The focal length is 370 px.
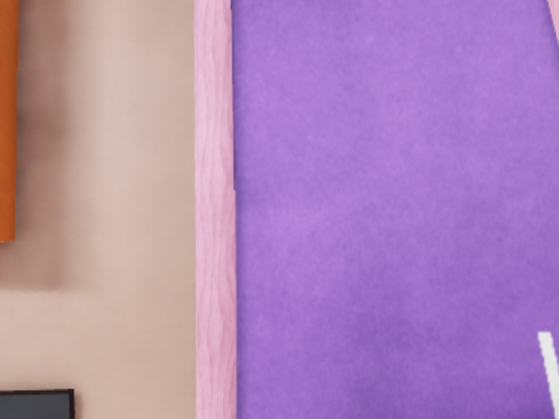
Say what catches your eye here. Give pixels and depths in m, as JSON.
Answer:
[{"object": "board", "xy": [216, 133], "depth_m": 0.165}]

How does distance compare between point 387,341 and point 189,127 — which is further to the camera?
point 189,127

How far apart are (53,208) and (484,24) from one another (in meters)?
0.257

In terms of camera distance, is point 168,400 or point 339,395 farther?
point 168,400

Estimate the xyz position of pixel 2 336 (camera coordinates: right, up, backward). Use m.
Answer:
(-0.184, -0.084, -0.230)

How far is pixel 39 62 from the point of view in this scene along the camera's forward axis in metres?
0.235

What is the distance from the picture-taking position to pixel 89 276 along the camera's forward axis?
235mm

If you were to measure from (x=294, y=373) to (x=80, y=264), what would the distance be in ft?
0.523

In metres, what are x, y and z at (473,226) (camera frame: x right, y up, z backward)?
(0.081, -0.007, -0.168)

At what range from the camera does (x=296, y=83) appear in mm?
163

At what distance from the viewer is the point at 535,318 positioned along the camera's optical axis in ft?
0.555

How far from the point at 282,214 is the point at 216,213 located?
0.029m

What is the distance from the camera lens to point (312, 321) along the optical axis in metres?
0.162

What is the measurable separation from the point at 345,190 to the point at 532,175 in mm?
79

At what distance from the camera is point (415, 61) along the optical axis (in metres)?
0.167

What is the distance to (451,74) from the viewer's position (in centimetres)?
16.8

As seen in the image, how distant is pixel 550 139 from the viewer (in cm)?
17.1
